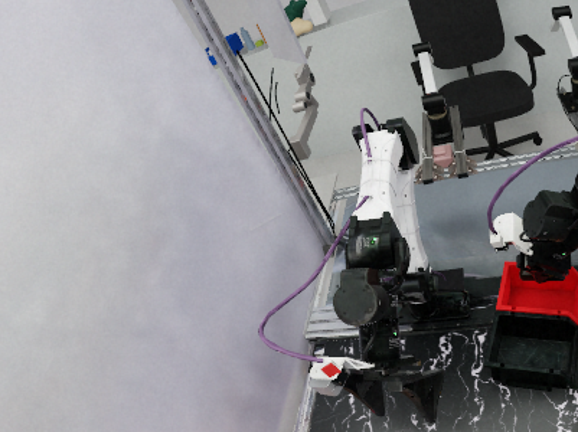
Question: Which is at a greater distance from the camera, the black bin at (519, 342) or the surface at (359, 288)? Answer in a sentence.
Answer: Between the black bin at (519, 342) and the surface at (359, 288), the one lying at greater depth is the black bin at (519, 342).

Question: What's the depth of the surface at (483, 22) in this frame? Answer in a sentence.
Answer: The distance from the camera to the surface at (483, 22) is 76.0 inches.

Question: Does the surface at (7, 333) lie farther from the camera than the surface at (139, 198)? (yes/no)
Answer: No.

